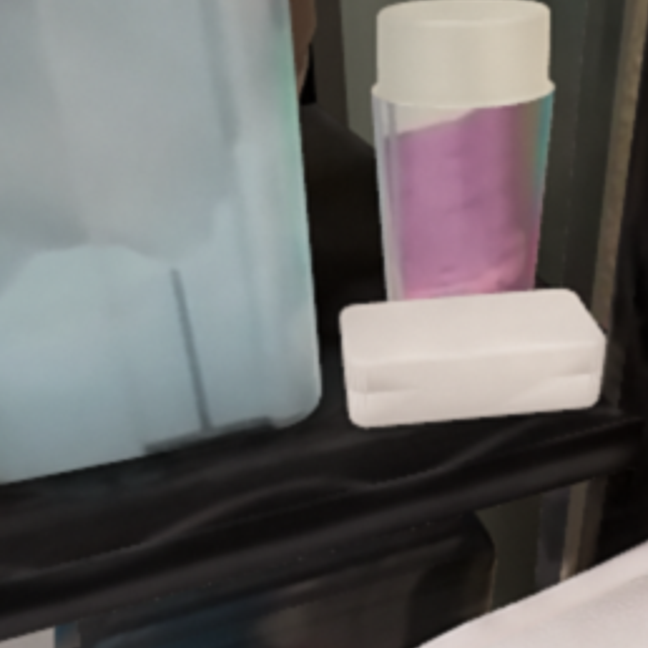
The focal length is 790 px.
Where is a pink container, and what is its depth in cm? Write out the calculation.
Location: (493, 207)
Endpoints: (379, 197), (542, 195)
Apparent size = sqrt((542 - 379)**2 + (197 - 195)**2) = 163 px
Actual size ~ 6.8 cm
Depth = focal length * actual size / apparent size = 790 * 6.8 / 163 = 33.0 cm
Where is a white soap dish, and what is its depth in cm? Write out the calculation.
Location: (523, 390)
Endpoints: (349, 408), (600, 390)
Apparent size = sqrt((600 - 349)**2 + (408 - 390)**2) = 252 px
Actual size ~ 9.2 cm
Depth = focal length * actual size / apparent size = 790 * 9.2 / 252 = 28.8 cm
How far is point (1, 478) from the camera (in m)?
0.264
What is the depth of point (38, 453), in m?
0.263
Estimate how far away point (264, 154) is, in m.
0.234
